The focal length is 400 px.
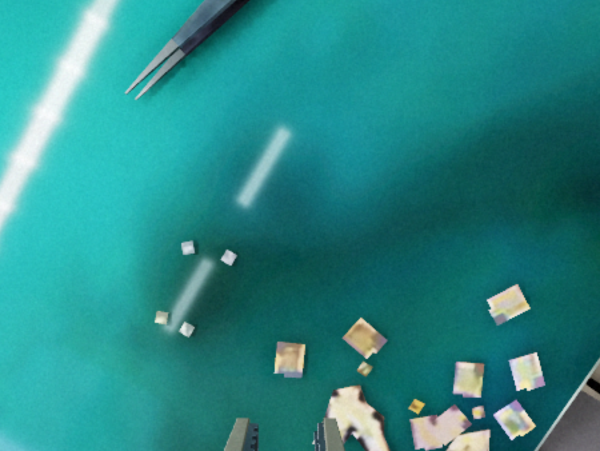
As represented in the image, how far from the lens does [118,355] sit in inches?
6.48

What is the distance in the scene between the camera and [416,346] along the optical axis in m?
0.162

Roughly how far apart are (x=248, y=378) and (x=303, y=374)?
22 mm

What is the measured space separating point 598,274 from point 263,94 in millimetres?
148

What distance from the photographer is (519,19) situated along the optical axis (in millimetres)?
150

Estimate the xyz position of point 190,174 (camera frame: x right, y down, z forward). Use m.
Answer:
(-0.043, -0.020, 0.157)

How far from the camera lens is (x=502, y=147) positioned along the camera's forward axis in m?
0.154

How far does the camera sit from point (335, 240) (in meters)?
0.159

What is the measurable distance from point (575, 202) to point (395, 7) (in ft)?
0.330

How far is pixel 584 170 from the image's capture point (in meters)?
0.154

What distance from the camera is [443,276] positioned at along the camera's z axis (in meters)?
0.159

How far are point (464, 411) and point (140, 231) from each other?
15.0 cm

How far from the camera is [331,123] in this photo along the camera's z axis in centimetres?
15.4

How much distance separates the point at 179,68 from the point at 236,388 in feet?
0.421

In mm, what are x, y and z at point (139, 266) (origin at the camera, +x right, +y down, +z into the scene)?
(-64, 16, 161)

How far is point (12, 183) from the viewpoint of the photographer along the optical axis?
0.159 meters

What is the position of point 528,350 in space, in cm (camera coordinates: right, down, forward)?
(9.2, 5.0, 16.2)

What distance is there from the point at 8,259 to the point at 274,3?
14.4 cm
